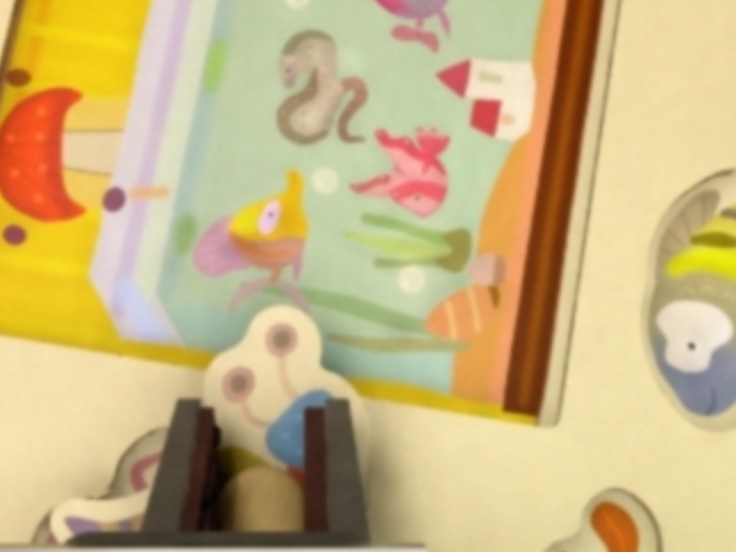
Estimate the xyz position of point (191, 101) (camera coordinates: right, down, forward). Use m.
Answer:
(-0.033, -0.032, 0.250)

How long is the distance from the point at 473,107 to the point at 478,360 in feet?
0.156

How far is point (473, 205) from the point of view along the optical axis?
9.77 inches

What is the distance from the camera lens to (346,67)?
0.832 feet

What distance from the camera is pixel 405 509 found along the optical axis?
0.753 feet

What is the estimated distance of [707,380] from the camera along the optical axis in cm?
24.2

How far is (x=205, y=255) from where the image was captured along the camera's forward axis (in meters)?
0.243

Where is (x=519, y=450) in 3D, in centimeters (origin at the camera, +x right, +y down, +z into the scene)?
(2.6, 3.0, 23.3)

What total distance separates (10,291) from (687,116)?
0.416 ft

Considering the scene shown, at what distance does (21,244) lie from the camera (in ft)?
0.793

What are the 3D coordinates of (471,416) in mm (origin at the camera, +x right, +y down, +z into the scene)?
(18, 25, 234)

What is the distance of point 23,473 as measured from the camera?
8.97 inches

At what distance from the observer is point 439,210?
0.248 metres

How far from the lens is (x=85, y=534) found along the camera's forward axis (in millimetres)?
94
